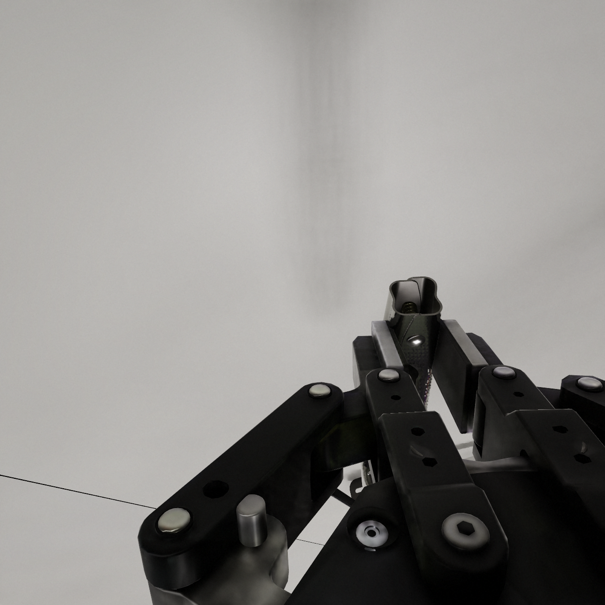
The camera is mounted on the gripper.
Point (364, 483) — how far ahead of the fingertips along the approach axis? Reply in plain English. Around 49 mm forward.
Point (414, 376) — how far ahead of the fingertips along the approach axis? Reply in plain English. Around 29 mm forward.
Point (423, 394) — how far ahead of the fingertips along the approach axis? Reply in plain English. Around 9 mm forward.
What planar move lines the claw up with point (414, 376), no forward motion? Reply in plain English. Translate 9 mm to the right and 27 mm down.
